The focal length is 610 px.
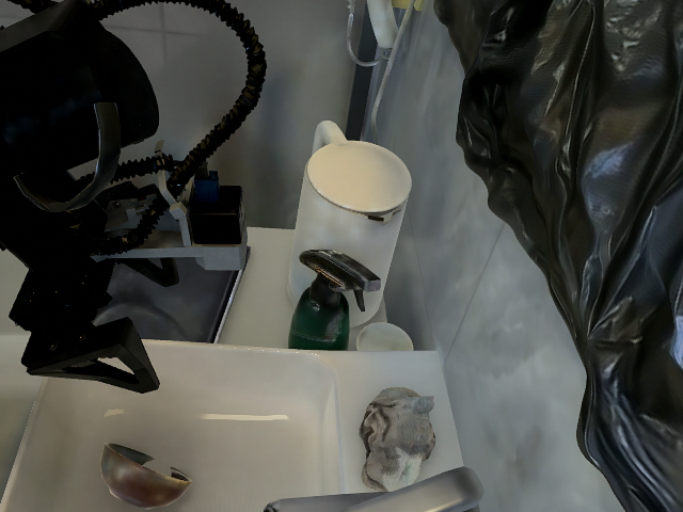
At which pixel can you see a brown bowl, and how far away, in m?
(129,481), 0.571 m

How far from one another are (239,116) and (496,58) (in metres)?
0.20

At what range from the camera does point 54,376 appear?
37.9cm

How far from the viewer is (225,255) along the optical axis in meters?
0.38

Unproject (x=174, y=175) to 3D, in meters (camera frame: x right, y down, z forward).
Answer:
(-0.093, -0.045, 0.340)

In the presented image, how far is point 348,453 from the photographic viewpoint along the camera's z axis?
601 millimetres

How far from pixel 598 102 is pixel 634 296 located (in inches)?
4.35

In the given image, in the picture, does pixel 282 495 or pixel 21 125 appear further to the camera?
pixel 282 495

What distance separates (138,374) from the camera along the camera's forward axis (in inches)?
15.76

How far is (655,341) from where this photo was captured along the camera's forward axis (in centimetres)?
27.7

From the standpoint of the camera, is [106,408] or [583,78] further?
[106,408]

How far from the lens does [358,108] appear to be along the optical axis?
1305mm

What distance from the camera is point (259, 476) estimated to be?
66.4 cm

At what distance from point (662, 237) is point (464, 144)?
27.9 cm

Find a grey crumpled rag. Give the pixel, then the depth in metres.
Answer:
(396, 451), 0.583 metres

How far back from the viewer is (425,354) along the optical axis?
2.296 feet

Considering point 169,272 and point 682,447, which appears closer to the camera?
point 682,447

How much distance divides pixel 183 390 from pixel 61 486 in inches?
6.01

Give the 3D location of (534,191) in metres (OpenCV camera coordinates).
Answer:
(0.132, -0.044, 0.419)
